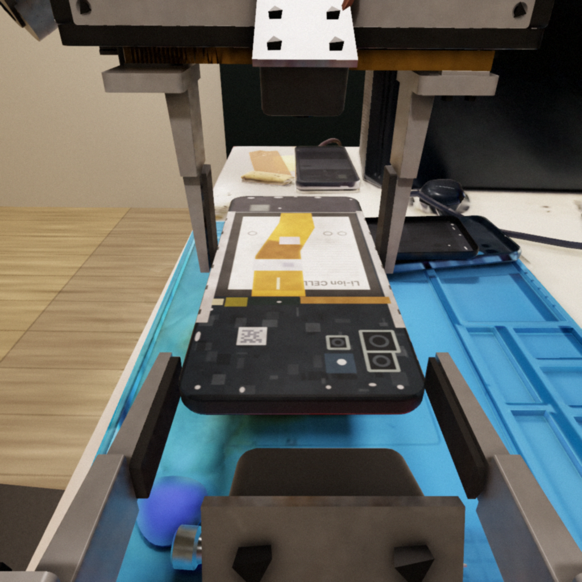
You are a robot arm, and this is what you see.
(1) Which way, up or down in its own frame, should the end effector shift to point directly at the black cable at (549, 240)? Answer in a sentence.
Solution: In the gripper frame, pointing straight at the black cable at (549, 240) requires the gripper to move down.
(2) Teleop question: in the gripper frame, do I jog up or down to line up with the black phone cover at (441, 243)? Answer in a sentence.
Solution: In gripper coordinates, the vertical direction toward the black phone cover at (441, 243) is down.
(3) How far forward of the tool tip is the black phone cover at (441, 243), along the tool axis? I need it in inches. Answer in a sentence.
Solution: Depth-wise, along the approach, the black phone cover at (441, 243) lies in front of the fingers by 10.0 in.
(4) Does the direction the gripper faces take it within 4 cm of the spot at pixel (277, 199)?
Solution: Yes.
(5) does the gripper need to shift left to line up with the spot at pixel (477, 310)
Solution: No.
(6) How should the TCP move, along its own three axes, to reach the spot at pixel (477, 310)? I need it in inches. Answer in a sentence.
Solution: In gripper coordinates, the offset from the fingertips to the spot at pixel (477, 310) is 5.5 in to the right, 3.3 in down and 6.9 in forward.
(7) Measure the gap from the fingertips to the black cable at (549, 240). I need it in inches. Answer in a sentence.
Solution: The black cable at (549, 240) is located 14.9 in from the end effector's fingertips.
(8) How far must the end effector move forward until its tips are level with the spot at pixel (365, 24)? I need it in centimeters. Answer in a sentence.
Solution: Along the gripper's pointing direction, the spot at pixel (365, 24) lies ahead of the fingertips by 4.1 cm.
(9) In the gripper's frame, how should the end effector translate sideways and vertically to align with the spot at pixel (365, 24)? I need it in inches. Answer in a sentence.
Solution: To line the gripper up with the spot at pixel (365, 24) in its own frame, it should move 0.7 in to the right and 4.0 in up.
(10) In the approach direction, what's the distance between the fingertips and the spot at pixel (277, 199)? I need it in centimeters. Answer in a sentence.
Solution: Counting only the direction the gripper points, the spot at pixel (277, 199) is ahead of the jaw tips by 13.2 cm.
